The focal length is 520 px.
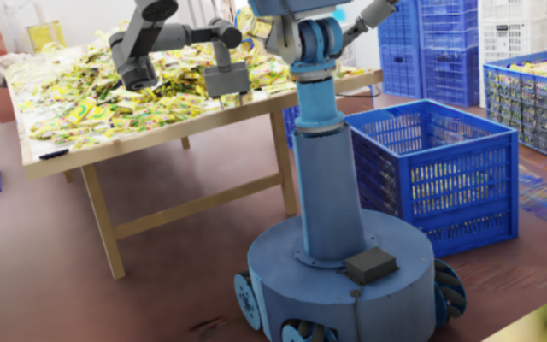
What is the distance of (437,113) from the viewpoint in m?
2.379

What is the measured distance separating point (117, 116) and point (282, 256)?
76.4 centimetres

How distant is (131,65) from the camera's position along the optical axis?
1.284m

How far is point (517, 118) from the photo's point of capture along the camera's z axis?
9.436 feet

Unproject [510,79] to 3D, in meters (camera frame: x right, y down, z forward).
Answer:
(1.293, -0.501, 2.852)

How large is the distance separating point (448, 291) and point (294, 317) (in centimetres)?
44.6

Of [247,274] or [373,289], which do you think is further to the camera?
[247,274]

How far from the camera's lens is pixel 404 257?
1458mm

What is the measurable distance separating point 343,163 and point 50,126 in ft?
3.377

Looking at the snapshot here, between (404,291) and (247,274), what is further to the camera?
(247,274)

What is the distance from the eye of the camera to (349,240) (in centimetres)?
147.0

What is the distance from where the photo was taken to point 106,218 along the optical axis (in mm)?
2090

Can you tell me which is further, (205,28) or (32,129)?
(32,129)

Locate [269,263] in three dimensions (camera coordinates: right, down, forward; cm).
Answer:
(-1.1, 27.3, 154.1)

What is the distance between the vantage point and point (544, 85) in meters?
2.567

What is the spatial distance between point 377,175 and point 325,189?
0.684 metres

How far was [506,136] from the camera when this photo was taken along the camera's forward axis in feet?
6.072
